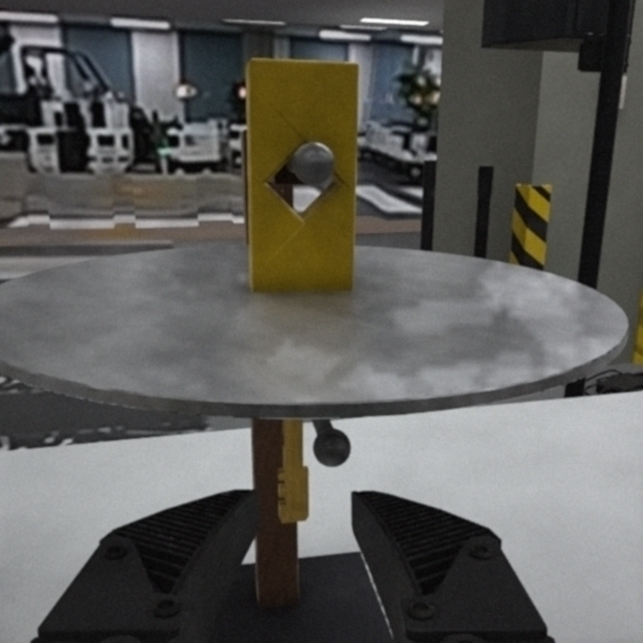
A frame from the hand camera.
> how far apart the key located at (295, 474) and the spot at (639, 554)
[inches]
12.0
> how far apart the spot at (63, 507) and the large grey disc located at (262, 315)
[inches]
15.2
> how far apart the spot at (360, 630) and the spot at (406, 479)
[inches]
7.6
> how far apart the spot at (43, 629) and the spot at (124, 461)
[inches]
17.7
> Out of the large grey disc located at (262, 315) and the key located at (295, 474), which one is the farther away?
key
> The spot at (360, 630) closer than the spot at (43, 629)?
No
> Is it the spot at (639, 554) or the spot at (257, 82) that's farther from the camera?
spot at (639, 554)
> quick q: the spot at (63, 507) under 10 in from the cam?
No
